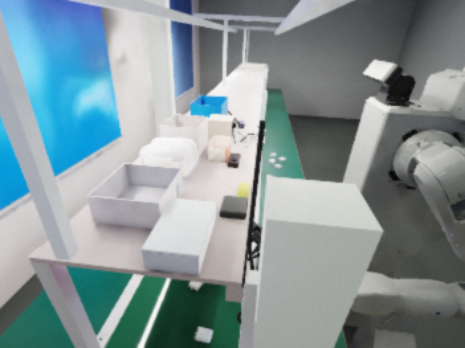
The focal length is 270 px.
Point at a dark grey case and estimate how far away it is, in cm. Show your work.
Pixel: (232, 209)
Edges: (221, 206), (247, 208)
Apparent size = √((247 − 221)² + (208 − 206)²) = 26 px
Real size ≈ 6.9 cm
Depth = focal length × real size / apparent size = 270 × 6.9 / 26 = 71.7 cm
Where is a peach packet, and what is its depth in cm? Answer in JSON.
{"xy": [224, 146], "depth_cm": 98.9}
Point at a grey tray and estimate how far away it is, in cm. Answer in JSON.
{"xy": [131, 183], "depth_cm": 82.1}
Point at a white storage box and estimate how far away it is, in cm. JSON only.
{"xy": [182, 266], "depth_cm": 52.8}
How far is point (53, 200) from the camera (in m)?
0.489
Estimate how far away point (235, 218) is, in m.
0.701
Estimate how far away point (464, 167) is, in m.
0.598
